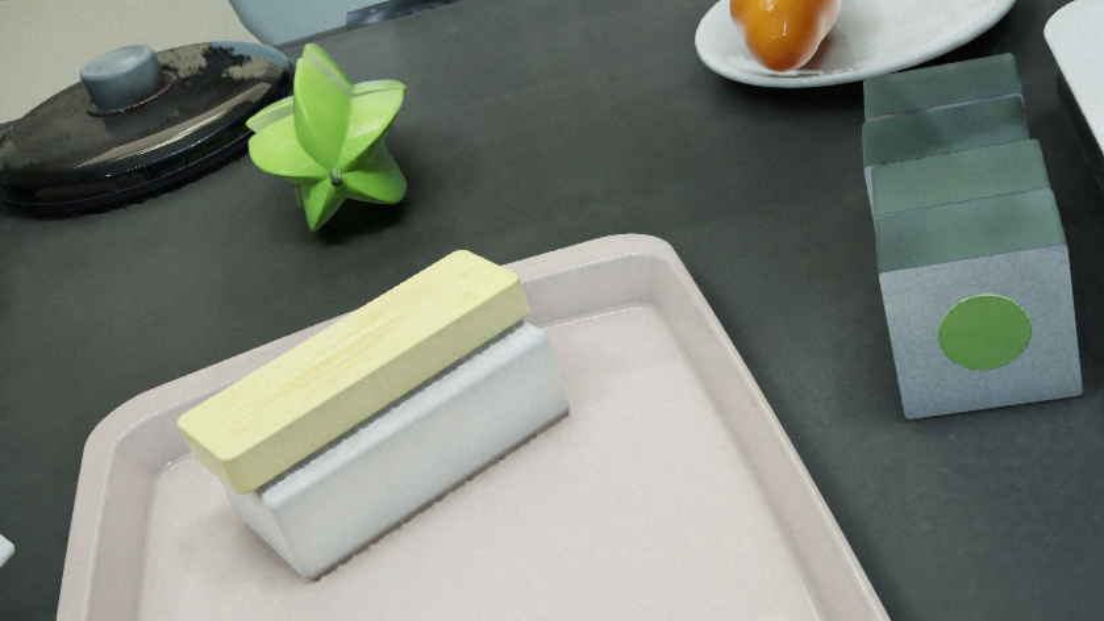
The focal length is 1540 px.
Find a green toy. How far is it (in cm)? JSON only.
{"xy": [299, 153], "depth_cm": 43.5}
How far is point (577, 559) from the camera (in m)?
0.306
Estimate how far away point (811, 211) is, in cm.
40.3
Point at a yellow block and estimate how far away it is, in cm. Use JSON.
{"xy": [270, 403], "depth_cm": 31.7}
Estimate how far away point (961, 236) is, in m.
0.305
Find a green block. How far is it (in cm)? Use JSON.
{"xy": [955, 183], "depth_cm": 32.2}
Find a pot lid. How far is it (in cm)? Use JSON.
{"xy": [129, 150], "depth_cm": 51.2}
